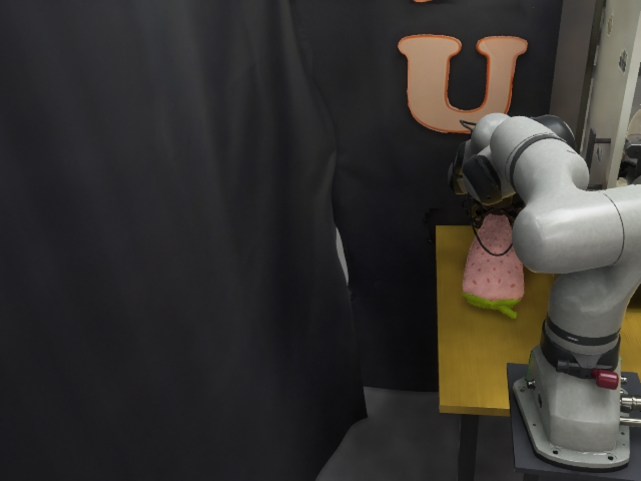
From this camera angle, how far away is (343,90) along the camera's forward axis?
1.775 meters

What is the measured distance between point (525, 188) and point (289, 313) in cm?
93.8

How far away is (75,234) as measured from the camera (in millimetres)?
738

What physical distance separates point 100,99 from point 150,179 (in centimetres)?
17.2

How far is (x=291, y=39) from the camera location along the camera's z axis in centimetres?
164.1

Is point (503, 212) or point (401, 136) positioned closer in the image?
point (503, 212)

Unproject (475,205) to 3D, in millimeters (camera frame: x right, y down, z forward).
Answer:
(451, -101, 1744)

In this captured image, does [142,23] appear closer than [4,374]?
No

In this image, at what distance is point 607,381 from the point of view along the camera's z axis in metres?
0.894

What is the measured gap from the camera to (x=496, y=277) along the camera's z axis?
61.34 inches

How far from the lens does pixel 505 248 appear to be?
1647 millimetres

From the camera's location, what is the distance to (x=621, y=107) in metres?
1.031

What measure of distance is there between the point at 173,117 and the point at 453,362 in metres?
0.861

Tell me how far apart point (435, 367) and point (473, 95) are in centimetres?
105.7

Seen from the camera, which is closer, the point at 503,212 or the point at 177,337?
the point at 177,337

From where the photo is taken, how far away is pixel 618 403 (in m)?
0.928

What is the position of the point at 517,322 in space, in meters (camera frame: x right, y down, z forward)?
(0.507, 0.210, 1.544)
